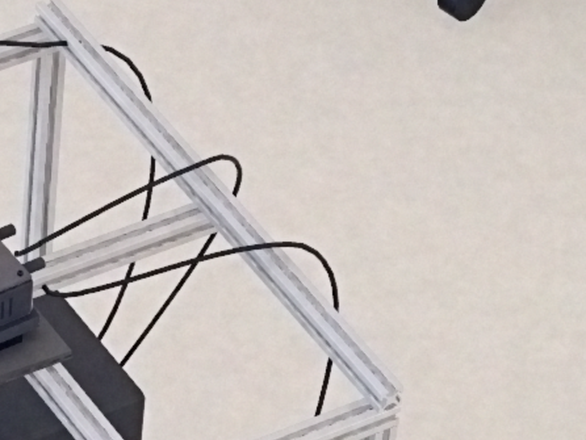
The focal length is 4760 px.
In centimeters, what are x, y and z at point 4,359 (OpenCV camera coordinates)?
(-20.9, 10.1, 344.4)

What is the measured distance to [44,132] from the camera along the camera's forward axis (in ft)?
12.558

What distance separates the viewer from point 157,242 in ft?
11.844

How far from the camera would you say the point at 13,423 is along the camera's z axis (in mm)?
3743

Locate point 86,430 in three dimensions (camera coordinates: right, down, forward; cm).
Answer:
(-14.8, 15.0, 340.5)

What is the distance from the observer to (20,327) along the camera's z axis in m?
3.438

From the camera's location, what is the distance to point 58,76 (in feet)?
12.455

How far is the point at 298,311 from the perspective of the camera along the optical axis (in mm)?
3539

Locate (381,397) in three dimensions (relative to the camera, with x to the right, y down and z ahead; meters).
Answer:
(0.064, 0.129, 3.461)

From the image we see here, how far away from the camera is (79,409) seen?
342.9cm

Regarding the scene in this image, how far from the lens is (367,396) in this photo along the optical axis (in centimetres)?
347.8

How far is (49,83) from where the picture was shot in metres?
3.795
